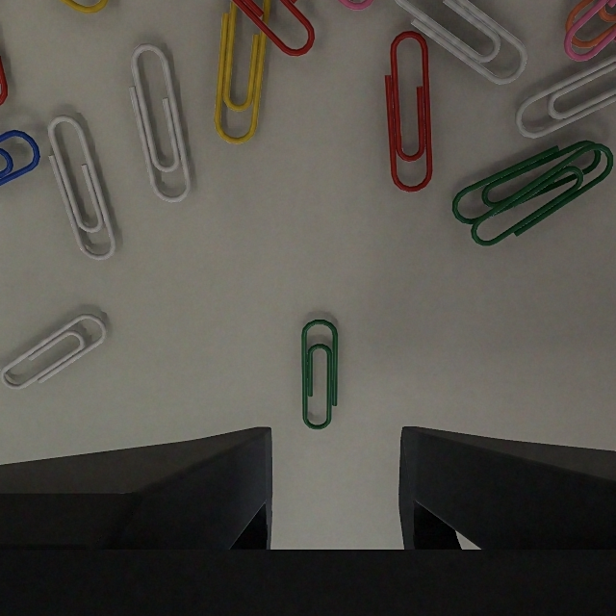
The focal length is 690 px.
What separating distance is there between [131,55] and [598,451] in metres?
0.09

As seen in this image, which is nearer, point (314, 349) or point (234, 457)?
point (234, 457)

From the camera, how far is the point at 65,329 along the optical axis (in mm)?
138

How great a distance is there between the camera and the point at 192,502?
1.93 inches

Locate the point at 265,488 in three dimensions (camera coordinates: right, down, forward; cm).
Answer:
(-0.6, 2.5, 9.3)

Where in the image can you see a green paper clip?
[305,384]

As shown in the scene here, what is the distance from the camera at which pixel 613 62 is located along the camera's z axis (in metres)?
0.11

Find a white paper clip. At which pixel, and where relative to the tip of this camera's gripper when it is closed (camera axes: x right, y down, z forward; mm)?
[139, 111], offset (-33, -59, 5)

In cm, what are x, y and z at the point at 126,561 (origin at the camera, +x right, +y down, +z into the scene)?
(-0.8, 1.1, 3.0)

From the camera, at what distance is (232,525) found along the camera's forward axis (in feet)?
0.22

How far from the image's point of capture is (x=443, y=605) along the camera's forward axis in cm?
2.9

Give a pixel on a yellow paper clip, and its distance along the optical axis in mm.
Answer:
(223, 52), 112 mm

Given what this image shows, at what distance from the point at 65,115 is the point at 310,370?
0.219 feet

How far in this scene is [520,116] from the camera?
0.384 feet

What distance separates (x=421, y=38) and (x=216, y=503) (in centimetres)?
8.5

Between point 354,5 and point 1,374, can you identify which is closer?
point 354,5

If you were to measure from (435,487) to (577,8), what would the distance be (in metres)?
0.08

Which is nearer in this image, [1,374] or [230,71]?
[230,71]

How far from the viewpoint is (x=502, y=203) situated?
122mm

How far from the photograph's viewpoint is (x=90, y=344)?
139mm

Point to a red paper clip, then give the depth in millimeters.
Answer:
(392, 112), 117 millimeters
